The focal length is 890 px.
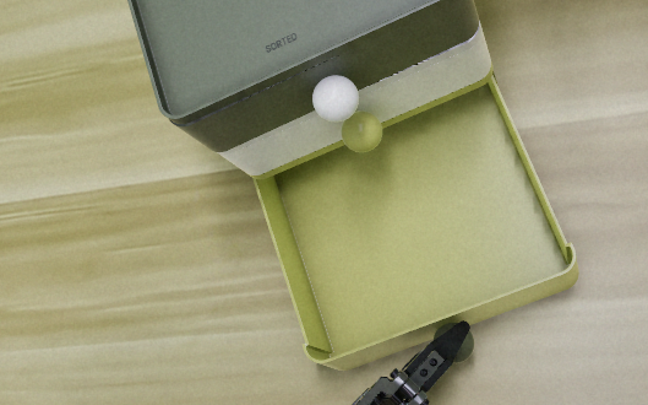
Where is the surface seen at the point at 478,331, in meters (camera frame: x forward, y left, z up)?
(0.670, -0.114, -0.096)

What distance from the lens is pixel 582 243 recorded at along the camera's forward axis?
0.663m

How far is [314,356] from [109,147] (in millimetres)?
285

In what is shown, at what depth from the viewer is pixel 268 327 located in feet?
2.349

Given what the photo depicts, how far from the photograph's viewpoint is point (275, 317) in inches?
28.20

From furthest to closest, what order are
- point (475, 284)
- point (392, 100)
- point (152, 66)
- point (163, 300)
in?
point (163, 300) → point (475, 284) → point (392, 100) → point (152, 66)

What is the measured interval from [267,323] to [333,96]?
9.70 inches

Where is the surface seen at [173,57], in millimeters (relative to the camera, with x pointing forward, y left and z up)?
(559, 96, 92)

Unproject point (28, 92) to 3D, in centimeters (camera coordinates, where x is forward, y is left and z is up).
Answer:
(83.3, 28.1, 10.4)

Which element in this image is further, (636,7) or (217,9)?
(636,7)

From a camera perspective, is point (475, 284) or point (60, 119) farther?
point (60, 119)

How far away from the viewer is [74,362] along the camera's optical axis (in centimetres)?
75.8

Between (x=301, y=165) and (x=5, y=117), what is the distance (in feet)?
1.006

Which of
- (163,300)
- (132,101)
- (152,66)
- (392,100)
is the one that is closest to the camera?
(152,66)

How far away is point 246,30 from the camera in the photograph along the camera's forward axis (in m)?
0.548

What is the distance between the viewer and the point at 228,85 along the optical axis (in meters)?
0.544

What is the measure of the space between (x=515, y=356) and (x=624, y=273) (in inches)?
3.86

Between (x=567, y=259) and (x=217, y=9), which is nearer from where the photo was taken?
(x=217, y=9)

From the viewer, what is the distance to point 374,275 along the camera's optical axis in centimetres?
69.7

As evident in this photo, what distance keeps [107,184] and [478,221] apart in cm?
32.9

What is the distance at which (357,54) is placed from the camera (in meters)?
0.536

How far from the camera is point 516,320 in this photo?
66.4 centimetres

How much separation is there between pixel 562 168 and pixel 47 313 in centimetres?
45.1
